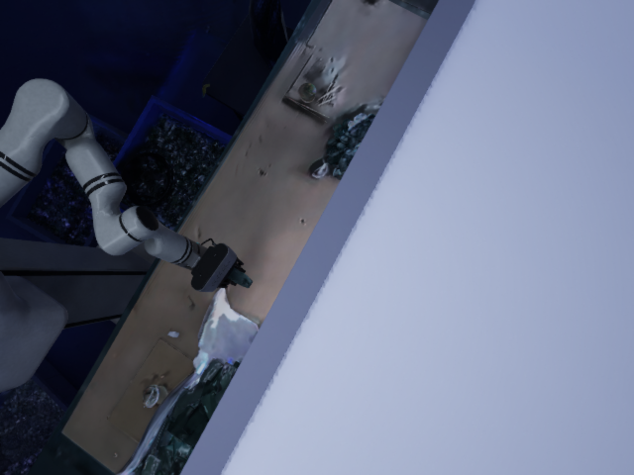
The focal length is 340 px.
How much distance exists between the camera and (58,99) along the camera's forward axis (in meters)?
0.498

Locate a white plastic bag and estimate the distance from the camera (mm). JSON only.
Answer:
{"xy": [230, 334], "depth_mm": 904}

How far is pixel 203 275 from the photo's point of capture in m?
0.633

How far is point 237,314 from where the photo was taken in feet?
2.975

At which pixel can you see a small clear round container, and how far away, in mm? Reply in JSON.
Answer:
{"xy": [151, 400], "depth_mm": 878}

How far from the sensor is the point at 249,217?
0.938 m

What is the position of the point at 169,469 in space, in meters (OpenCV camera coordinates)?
(-0.368, 0.581, 0.855)

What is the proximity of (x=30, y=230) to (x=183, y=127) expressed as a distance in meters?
0.920

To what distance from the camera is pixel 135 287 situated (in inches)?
51.80

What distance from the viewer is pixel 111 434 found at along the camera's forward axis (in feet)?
2.982

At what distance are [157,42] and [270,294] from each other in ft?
5.771

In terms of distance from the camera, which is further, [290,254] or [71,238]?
[71,238]

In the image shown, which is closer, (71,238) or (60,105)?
(60,105)

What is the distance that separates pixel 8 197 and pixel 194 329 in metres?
0.518

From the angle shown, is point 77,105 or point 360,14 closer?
point 77,105

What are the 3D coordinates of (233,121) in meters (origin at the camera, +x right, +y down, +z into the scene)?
(-0.443, -0.617, 1.810)

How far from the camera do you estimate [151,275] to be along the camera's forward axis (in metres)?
0.949

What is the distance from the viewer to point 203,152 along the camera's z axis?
1252 mm

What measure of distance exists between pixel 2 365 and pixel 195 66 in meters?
1.679

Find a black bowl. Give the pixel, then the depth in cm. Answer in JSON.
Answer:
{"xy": [143, 163], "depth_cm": 126.4}
